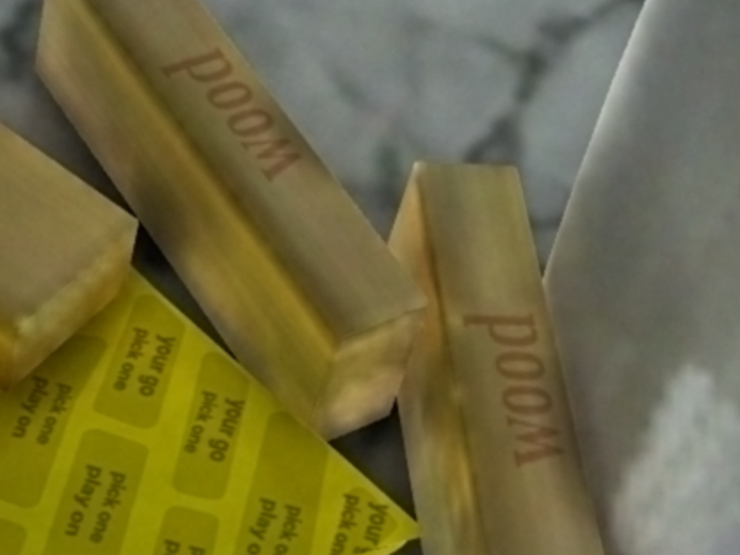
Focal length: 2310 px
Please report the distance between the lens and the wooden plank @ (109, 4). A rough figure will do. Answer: 32 centimetres
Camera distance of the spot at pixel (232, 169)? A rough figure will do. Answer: 30 centimetres
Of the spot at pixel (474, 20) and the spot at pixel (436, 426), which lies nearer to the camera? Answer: the spot at pixel (436, 426)
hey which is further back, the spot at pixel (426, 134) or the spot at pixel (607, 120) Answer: the spot at pixel (426, 134)
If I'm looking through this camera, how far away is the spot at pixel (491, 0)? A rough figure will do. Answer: 37 centimetres
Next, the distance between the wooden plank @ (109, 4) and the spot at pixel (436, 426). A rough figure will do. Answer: 7 centimetres
